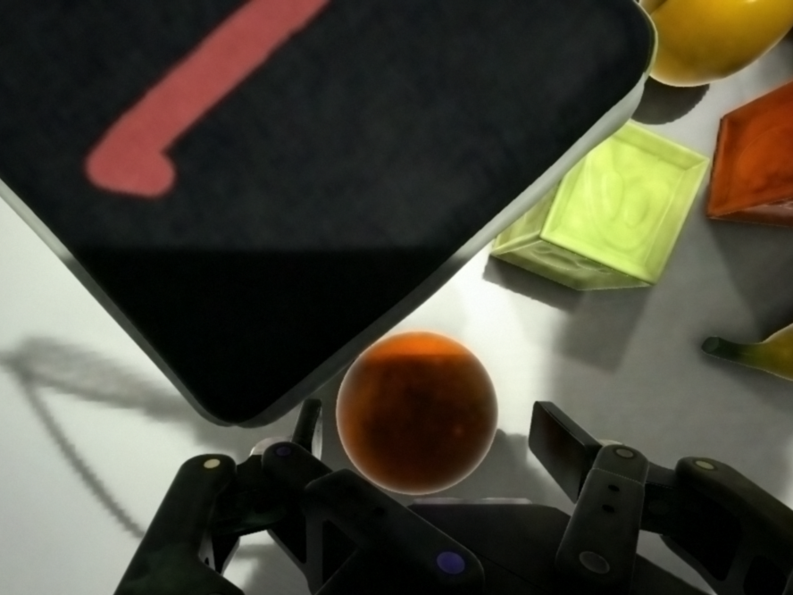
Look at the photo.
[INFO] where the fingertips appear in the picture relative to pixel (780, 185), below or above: Below.
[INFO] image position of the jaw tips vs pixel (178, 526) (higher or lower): Higher.
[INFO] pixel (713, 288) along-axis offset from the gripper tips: 0.053m.
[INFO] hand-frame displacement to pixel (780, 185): Right by 0.164m, then up by 0.094m, then forward by 0.028m.
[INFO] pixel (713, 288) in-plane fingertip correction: Right by 0.169m, then up by 0.044m.
